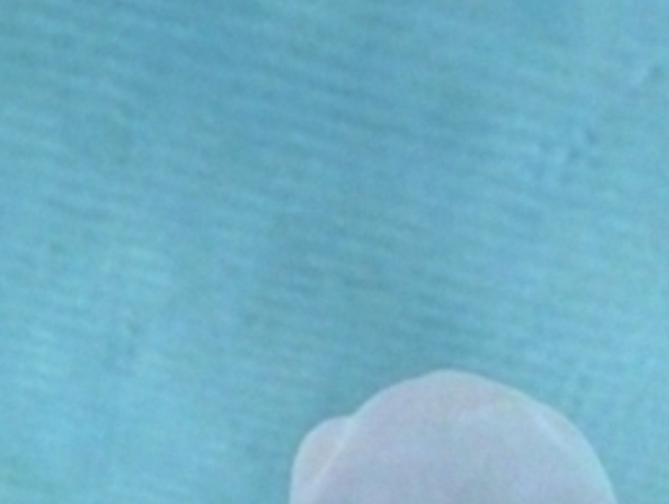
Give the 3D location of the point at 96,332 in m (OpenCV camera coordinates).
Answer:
(-0.035, 0.012, 0.175)

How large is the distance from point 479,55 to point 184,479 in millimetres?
79

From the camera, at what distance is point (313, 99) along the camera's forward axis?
0.526 feet

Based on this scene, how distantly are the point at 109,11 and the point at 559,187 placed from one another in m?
0.066

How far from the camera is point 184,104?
0.162 meters

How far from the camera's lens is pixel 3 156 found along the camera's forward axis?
0.166m

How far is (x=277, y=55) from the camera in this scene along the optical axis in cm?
15.8

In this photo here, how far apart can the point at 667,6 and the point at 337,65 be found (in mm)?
45

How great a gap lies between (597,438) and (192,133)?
7.5 cm

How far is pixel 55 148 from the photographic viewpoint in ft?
0.542

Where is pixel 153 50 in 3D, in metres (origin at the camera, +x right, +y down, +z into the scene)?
(-0.024, -0.027, 0.159)

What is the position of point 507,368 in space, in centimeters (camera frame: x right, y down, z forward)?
(2.6, 1.7, 17.2)

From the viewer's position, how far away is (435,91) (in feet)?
0.520

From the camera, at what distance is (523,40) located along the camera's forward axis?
0.155 metres

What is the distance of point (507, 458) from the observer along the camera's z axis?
114 mm

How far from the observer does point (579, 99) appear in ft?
0.517
